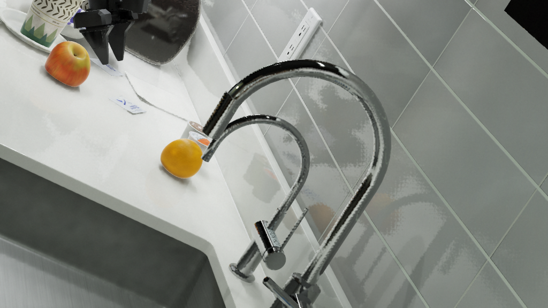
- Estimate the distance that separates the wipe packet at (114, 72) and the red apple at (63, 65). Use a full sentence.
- The distance separating the wipe packet at (114, 72) and the red apple at (63, 65) is roughly 0.9 ft.
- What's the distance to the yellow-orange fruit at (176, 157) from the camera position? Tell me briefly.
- The yellow-orange fruit at (176, 157) sits 7.8 ft from the camera.
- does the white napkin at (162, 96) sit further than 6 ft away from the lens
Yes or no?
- Yes
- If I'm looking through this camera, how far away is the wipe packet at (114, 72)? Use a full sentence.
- Along the camera's viewing axis, the wipe packet at (114, 72) is 9.0 ft out.
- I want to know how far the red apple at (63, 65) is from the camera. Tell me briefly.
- The red apple at (63, 65) sits 8.2 ft from the camera.
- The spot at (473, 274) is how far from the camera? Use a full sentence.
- From where the picture was taken, the spot at (473, 274) is about 5.8 ft away.
